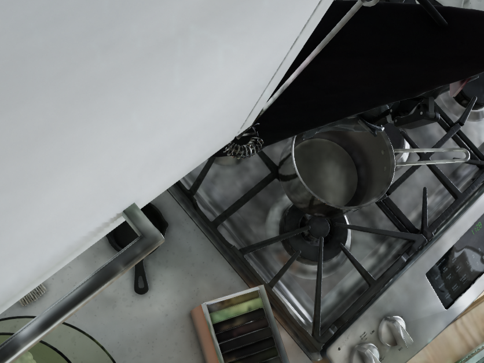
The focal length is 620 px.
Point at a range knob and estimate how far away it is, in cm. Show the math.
Pixel: (393, 333)
Endpoints: (385, 316), (399, 346)
Span in pixels = √((399 − 385)² + (346 − 316)²) = 33 px
Physical span ≈ 5.4 cm
Distance = focal length × physical span ÷ span in pixels = 620 × 5.4 ÷ 33 = 101.5 cm
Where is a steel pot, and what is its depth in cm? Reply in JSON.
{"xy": [334, 168], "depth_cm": 105.4}
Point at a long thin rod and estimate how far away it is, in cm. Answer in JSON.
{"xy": [306, 62], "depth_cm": 46.2}
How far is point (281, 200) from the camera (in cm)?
110.1
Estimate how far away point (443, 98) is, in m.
1.253
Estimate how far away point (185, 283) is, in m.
0.989
